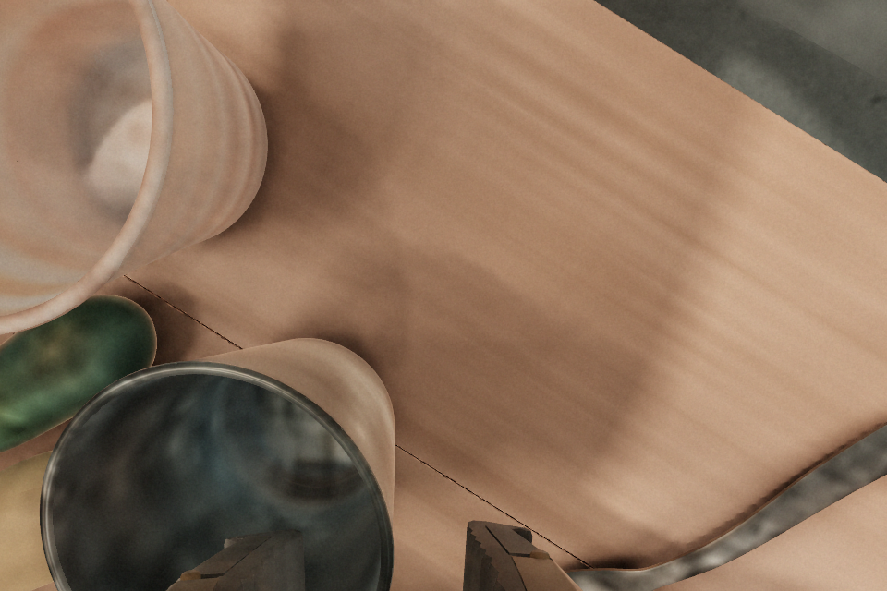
closest to claw, the point at [4, 40] or the point at [92, 229]	point at [92, 229]
the point at [272, 441] L/R of the fingertips	left
remaining stroke from the jaw tips to the point at [272, 441] (centimetres)	6.7
